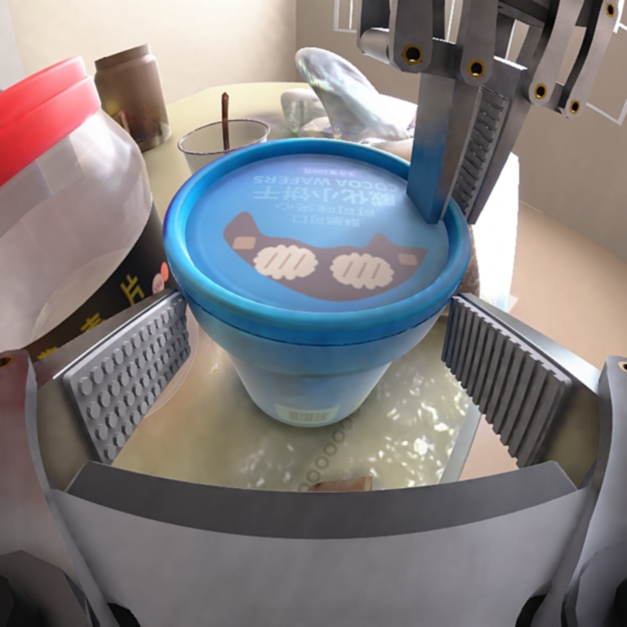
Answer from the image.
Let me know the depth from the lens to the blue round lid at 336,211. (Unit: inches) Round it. approximately 5 in
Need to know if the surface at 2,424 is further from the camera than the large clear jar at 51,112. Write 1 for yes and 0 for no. 0
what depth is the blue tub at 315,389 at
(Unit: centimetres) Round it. approximately 13 cm
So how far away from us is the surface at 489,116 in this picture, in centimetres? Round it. approximately 8 cm
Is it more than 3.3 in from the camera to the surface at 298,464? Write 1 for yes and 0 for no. 1
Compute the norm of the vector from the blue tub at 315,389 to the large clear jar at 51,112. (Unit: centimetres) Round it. approximately 15 cm
